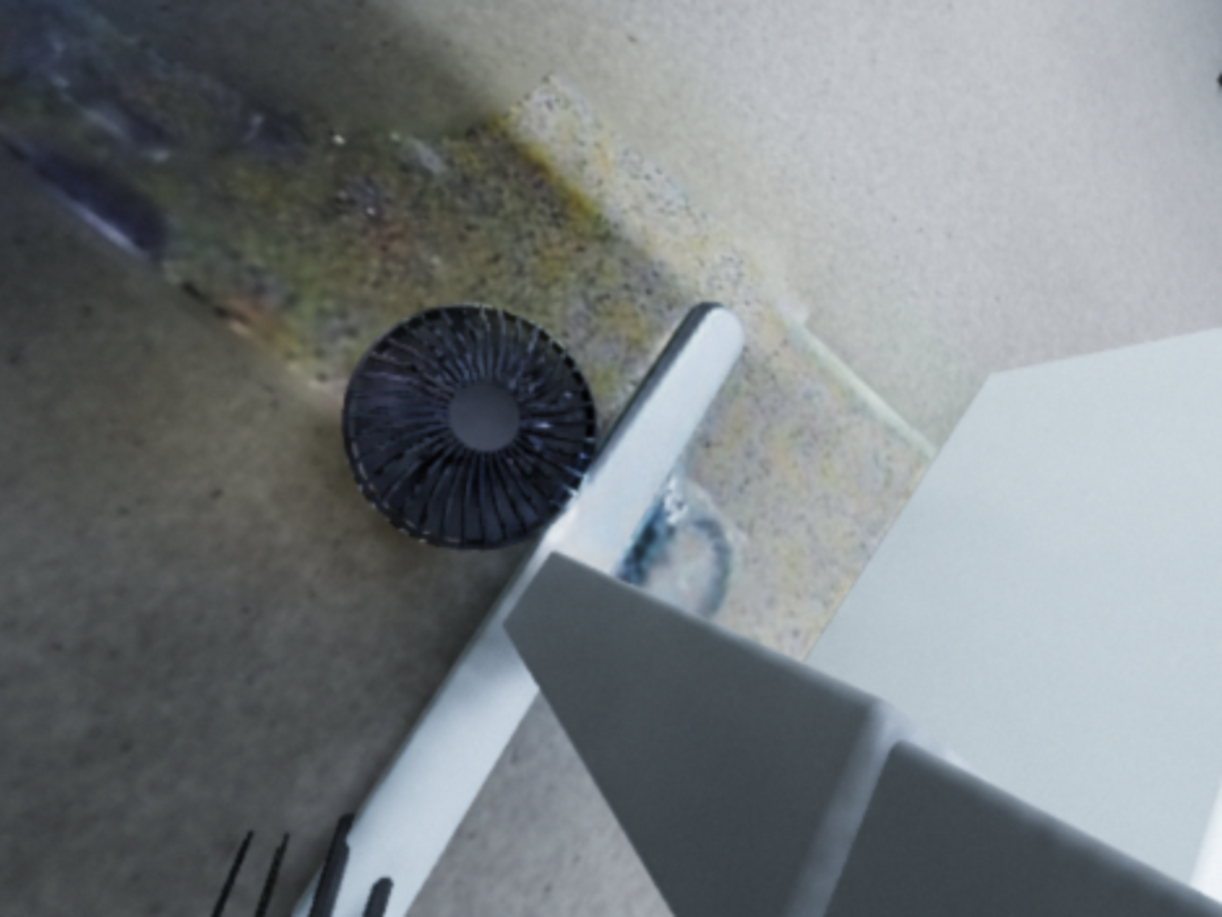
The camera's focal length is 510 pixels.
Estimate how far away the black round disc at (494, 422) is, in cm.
40.7
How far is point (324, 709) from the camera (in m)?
0.424
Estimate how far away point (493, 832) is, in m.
0.451
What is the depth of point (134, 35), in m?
0.445
